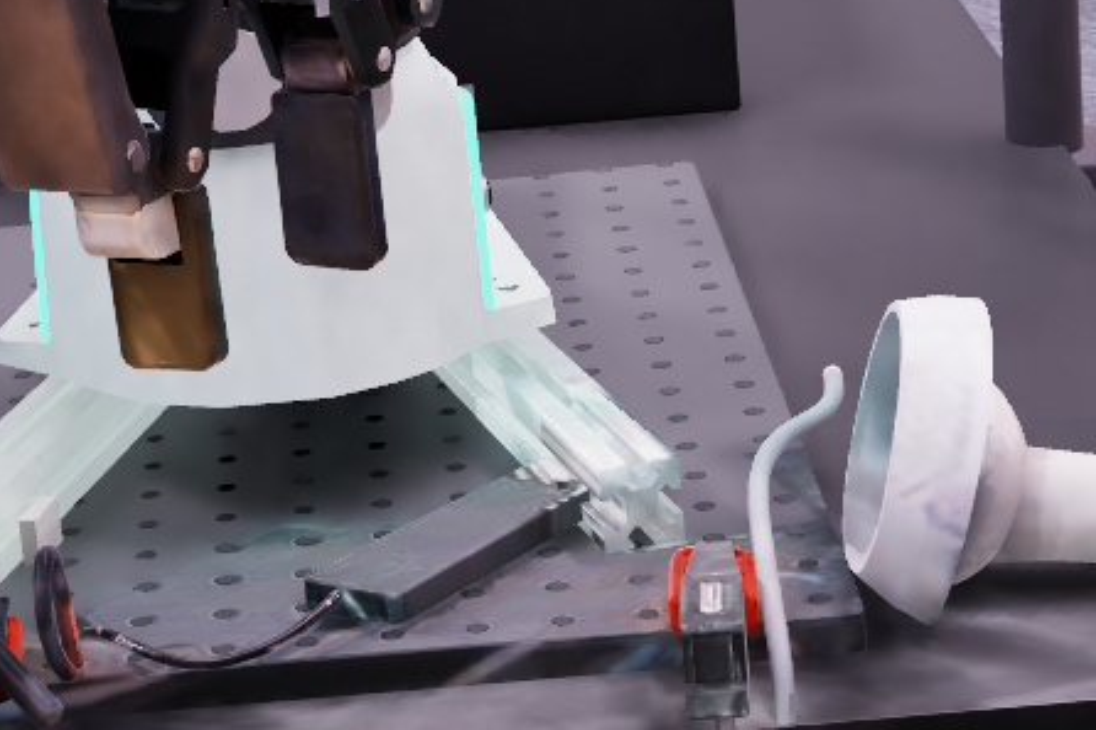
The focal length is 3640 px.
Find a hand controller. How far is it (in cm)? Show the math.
Pixel: (930, 514)
Endpoints: (969, 297), (969, 576)
Size in the image = 576 - 297 = 279 px
Physical size ≈ 8.6 cm
Depth = focal length * physical size / size in the image = 3640 * 8.6 / 279 = 112.2 cm
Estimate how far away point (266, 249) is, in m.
1.15
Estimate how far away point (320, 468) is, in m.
1.23
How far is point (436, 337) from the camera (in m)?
1.18
